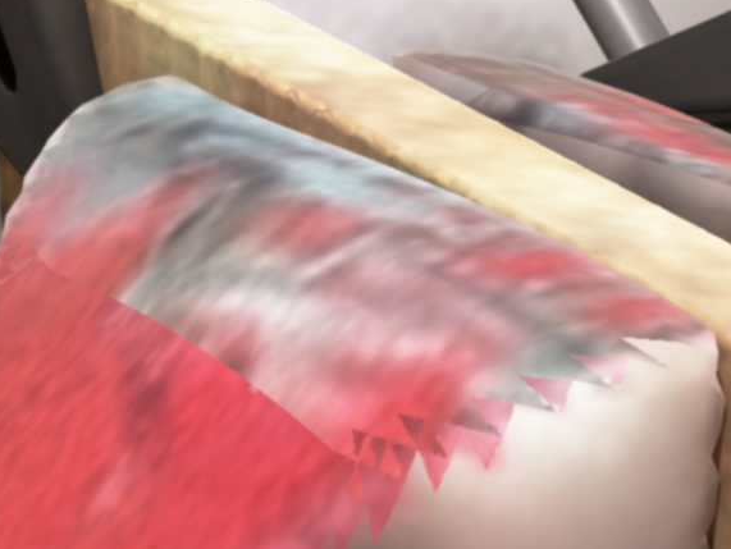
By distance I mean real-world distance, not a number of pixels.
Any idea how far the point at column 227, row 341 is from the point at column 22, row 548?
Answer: 27 millimeters
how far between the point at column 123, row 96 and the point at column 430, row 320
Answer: 77 millimeters
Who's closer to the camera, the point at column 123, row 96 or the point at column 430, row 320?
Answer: The point at column 430, row 320
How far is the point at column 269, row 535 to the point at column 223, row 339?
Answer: 25 millimeters
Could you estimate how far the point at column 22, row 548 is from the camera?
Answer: 358 millimeters
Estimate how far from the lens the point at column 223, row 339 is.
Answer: 354 millimeters
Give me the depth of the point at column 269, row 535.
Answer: 335 millimeters
